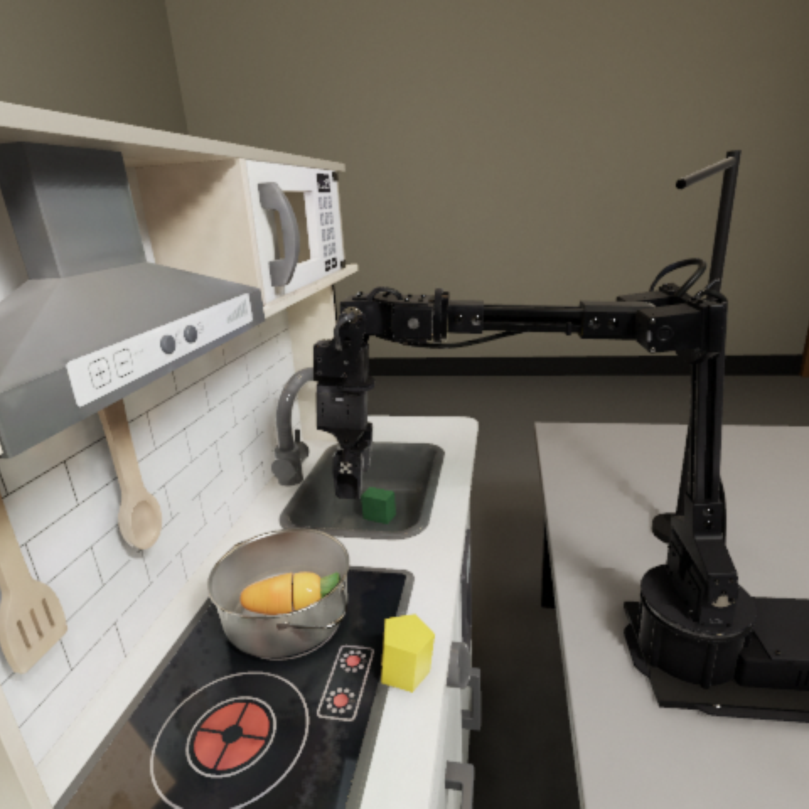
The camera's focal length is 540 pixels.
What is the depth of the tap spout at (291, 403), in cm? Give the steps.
Actual span ≈ 10.8 cm
Edge pixels: (279, 447), (301, 369)
Span in pixels = sqrt((301 - 279)^2 + (447 - 369)^2) = 81 px
Distance = focal length * actual span / span in pixels = 540 * 10.8 / 81 = 72.0 cm
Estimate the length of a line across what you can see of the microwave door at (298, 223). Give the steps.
Actual span ≈ 12.3 cm
Edge pixels: (290, 165), (307, 284)
Span in pixels = sqrt((307 - 290)^2 + (284 - 165)^2) = 120 px
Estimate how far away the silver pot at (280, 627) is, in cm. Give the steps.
Actual span ≈ 10.8 cm
Edge pixels: (219, 613), (348, 570)
Span in pixels = sqrt((348 - 219)^2 + (613 - 570)^2) = 136 px
Distance = focal length * actual span / span in pixels = 540 * 10.8 / 136 = 42.9 cm
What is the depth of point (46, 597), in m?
0.353
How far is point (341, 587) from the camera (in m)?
0.456
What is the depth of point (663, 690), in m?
0.520
